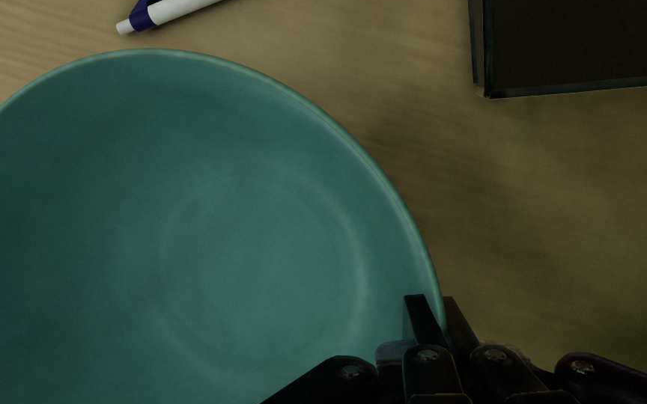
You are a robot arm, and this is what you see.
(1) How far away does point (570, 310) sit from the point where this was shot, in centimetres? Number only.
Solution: 26.8
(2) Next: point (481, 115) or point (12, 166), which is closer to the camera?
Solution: point (12, 166)
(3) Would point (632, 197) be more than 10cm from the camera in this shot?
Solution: Yes.
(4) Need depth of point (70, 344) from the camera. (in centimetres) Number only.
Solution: 22.2
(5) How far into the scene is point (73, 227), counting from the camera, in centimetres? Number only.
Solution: 21.9
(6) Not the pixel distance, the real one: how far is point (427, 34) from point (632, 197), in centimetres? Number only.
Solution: 12.8
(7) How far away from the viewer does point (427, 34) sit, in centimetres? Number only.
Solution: 25.1
